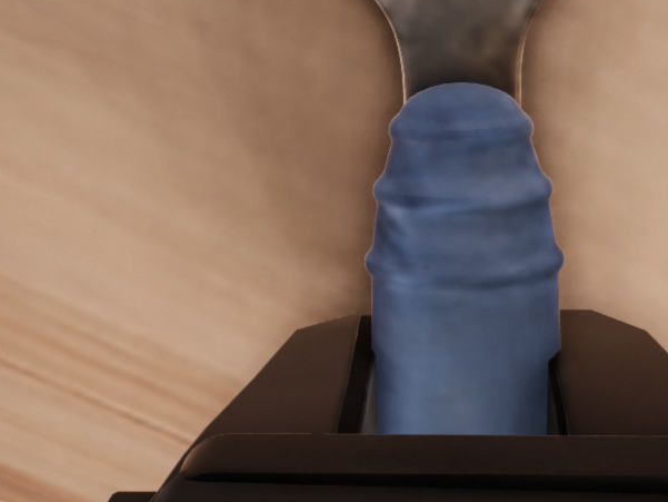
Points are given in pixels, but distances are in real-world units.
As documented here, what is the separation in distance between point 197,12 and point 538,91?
1.63 inches

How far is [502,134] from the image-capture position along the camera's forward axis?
0.088m

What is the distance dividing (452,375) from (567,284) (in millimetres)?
32

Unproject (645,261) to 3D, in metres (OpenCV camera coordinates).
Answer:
(0.041, 0.001, 0.115)

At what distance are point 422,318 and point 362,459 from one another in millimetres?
53

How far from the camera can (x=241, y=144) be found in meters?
0.116

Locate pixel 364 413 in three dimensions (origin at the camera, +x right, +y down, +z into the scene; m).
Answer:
(0.003, 0.015, 0.085)

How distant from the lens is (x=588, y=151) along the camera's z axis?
110 millimetres

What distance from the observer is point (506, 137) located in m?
0.089

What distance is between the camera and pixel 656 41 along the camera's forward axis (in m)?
0.102

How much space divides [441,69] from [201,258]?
0.150 ft

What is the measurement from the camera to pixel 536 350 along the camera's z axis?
0.093 metres

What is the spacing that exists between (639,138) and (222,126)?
0.052 meters

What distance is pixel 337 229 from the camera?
119 millimetres

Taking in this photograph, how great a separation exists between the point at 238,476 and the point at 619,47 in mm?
81

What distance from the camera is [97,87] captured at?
4.54 inches

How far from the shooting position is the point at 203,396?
0.439ft

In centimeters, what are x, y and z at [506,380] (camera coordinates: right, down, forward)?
(1.8, 1.3, 9.4)
